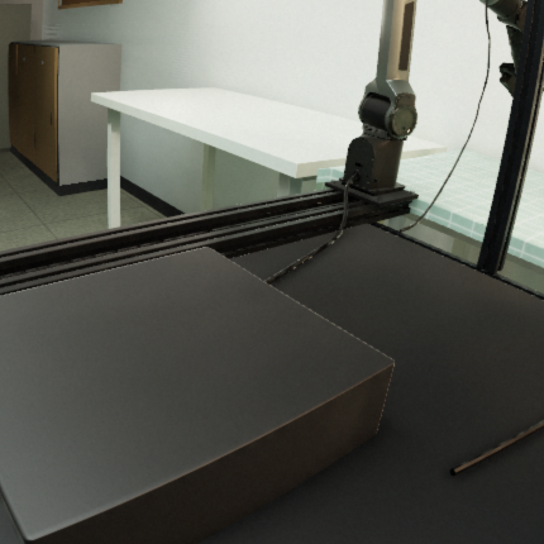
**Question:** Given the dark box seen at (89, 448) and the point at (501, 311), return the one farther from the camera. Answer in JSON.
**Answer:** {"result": "point at (501, 311)"}

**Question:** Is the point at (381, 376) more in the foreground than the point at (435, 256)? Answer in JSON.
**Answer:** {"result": true}

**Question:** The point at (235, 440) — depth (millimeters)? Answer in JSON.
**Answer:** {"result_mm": 271}

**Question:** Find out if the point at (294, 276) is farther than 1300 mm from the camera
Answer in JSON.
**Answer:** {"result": false}

